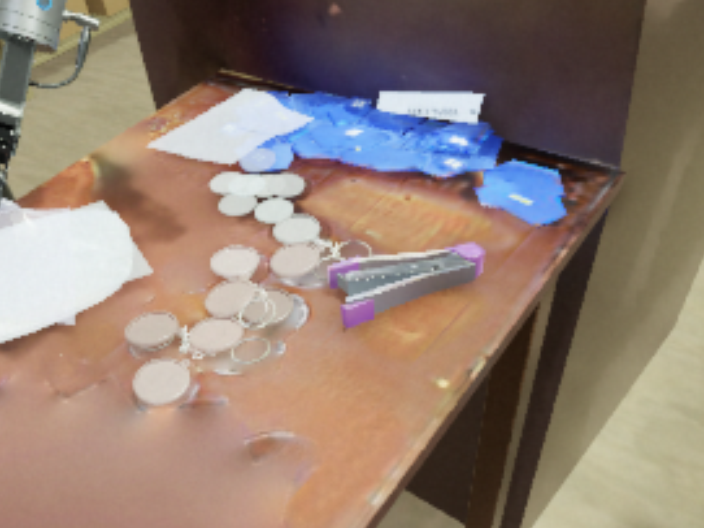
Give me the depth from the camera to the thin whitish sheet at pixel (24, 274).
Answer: ~55.3 cm
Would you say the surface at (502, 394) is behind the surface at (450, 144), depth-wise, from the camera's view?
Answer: yes
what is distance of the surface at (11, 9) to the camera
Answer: ~55.0 cm
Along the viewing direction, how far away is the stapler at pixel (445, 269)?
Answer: ~53.1 cm
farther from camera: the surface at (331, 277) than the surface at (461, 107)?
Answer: no
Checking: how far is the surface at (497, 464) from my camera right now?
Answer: ~89.6 cm
